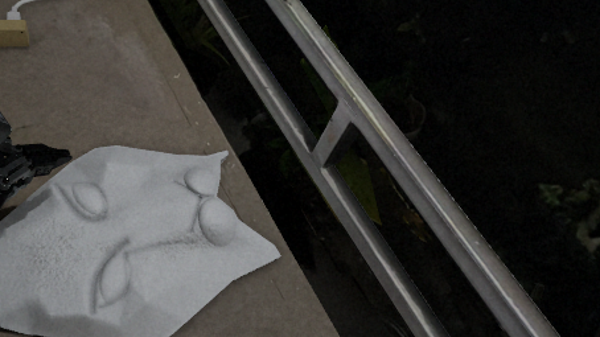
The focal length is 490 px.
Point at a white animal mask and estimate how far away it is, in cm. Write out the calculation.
Position in the image: (127, 278)
Edges: (9, 329), (220, 177)
Apparent size = sqrt((220 - 9)^2 + (329 - 177)^2) = 260 px
Actual size: about 30.9 cm
Distance from the camera = focal length * actual size / apparent size = 490 * 30.9 / 260 = 58.2 cm
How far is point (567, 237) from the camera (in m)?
1.51
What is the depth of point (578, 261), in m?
1.48
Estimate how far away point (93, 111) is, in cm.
75.0
